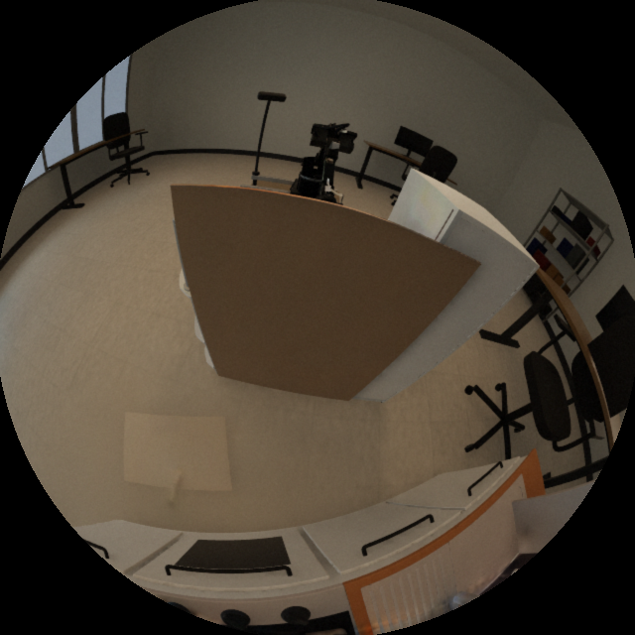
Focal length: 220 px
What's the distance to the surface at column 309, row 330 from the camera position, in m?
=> 0.564 m.
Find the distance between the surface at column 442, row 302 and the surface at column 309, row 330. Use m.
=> 0.330 m.
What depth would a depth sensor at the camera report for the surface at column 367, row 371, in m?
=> 0.714 m.
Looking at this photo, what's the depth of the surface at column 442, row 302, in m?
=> 0.441 m.
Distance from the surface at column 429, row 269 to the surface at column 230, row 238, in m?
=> 0.375 m.
